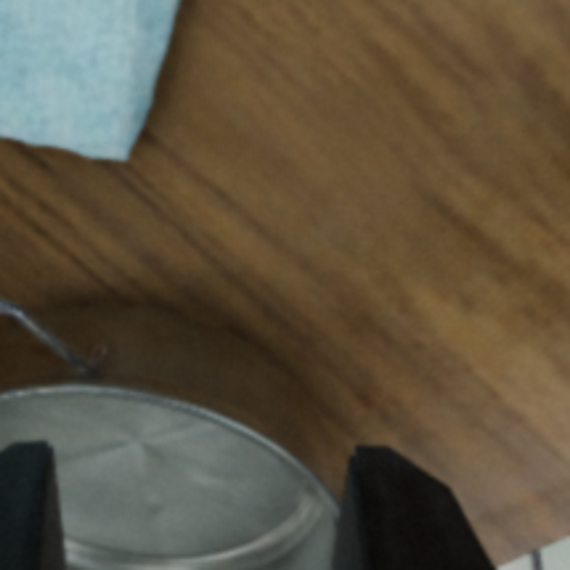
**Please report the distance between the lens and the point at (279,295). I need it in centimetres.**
By my estimate, the point at (279,295) is 20.7 centimetres from the camera.

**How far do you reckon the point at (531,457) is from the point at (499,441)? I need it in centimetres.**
The straight-line distance between the point at (531,457) and the point at (499,441) is 0.9 centimetres.

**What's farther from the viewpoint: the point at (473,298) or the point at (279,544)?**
Of the point at (473,298) and the point at (279,544), the more remote from the camera is the point at (279,544).

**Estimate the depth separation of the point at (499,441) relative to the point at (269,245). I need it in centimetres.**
Seen from the camera, the point at (499,441) lies further off than the point at (269,245) by about 3.3 centimetres.

